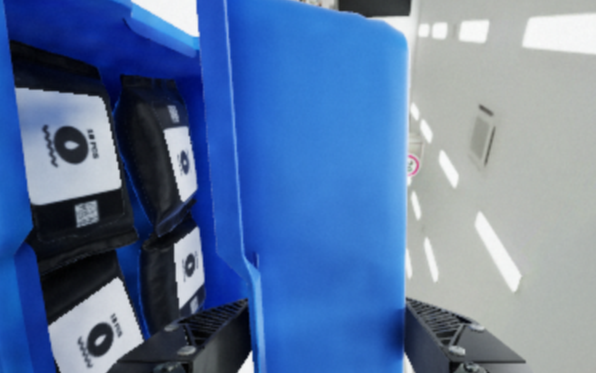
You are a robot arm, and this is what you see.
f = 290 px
- distance from camera to point column 106, row 327: 223 mm
- additional distance the black package at column 147, row 111 beyond the blue bin at column 309, row 154: 129 mm
- measured depth of point column 55, row 295: 199 mm
- point column 403, row 119 z-depth: 119 mm
- point column 152, row 184 distance to camera: 256 mm
- camera range to point column 219, row 261: 361 mm
- point column 227, row 343 distance from viewpoint: 124 mm
- estimated 3D distance, the blue bin at column 309, row 154 to the black package at column 147, row 111: 183 mm
